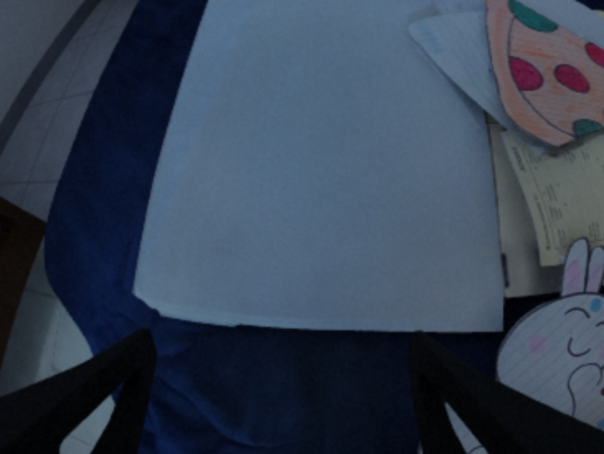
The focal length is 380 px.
Is the distance from the camera to the cream booklet at (575, 189) smaller than the distance from the camera to the white paper sheet at (603, 32)? Reply YES or NO.
YES

Pixel (601, 248) or the large white rectangular sheet at (382, 189): which one is farther away from the camera?
the large white rectangular sheet at (382, 189)

Guess how far pixel (198, 15) is from the lens. Use cm.
31.4 cm

Camera-to-pixel (386, 306) range, in cm?
20.9 cm

How much further from the lens than pixel (443, 392) is pixel (588, 327), in cm?
6.6 cm

